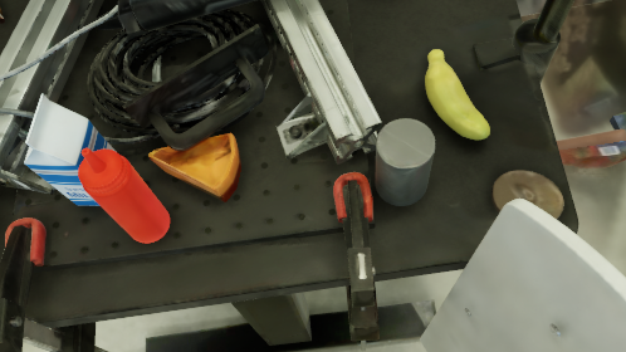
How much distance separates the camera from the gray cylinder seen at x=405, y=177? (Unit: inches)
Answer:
15.4 inches.
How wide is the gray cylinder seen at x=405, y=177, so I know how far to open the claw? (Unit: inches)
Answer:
Somewhere near 1.6 inches.
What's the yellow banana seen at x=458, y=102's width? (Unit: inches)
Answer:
About 1.1 inches.
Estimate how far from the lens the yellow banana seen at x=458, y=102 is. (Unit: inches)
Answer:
About 17.2 inches from the camera.
